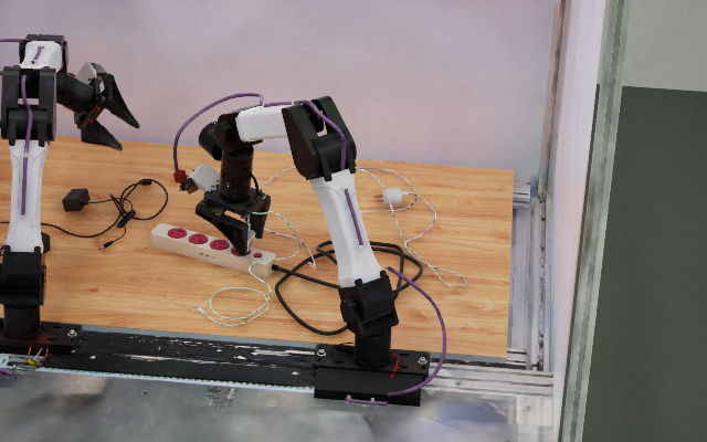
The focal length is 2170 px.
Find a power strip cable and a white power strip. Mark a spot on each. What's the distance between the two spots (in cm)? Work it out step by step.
Power strip cable: pixel (287, 271), depth ≈ 400.8 cm
White power strip: pixel (181, 242), depth ≈ 406.0 cm
Gap in the image plane ≈ 20.7 cm
Depth gap = 406.0 - 400.8 = 5.2 cm
Distance = √(gap in the image plane² + depth gap²) = √(20.7² + 5.2²) = 21.3 cm
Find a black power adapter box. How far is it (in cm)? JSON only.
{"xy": [80, 197], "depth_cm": 418.7}
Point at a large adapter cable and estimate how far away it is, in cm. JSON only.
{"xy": [120, 208], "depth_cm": 417.3}
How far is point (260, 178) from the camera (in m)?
4.35
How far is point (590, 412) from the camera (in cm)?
501.8
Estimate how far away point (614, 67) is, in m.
3.12
